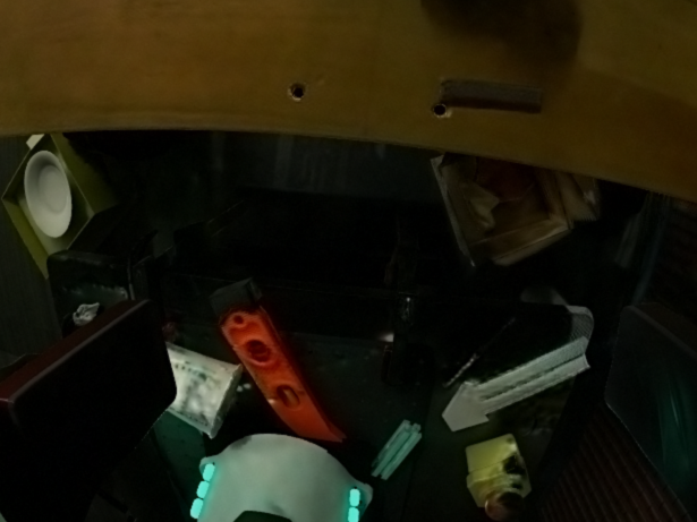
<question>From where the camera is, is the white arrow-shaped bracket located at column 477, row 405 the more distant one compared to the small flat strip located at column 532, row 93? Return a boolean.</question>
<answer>true</answer>
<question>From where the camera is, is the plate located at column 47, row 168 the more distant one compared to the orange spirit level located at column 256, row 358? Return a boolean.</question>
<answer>true</answer>
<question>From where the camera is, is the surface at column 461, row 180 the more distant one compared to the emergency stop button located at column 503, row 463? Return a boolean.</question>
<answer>true</answer>
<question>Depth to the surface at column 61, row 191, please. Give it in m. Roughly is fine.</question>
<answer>~0.90 metres</answer>
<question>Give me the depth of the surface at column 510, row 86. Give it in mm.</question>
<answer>~203 millimetres</answer>
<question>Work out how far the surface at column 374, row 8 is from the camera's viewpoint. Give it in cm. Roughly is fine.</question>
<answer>~20 centimetres</answer>
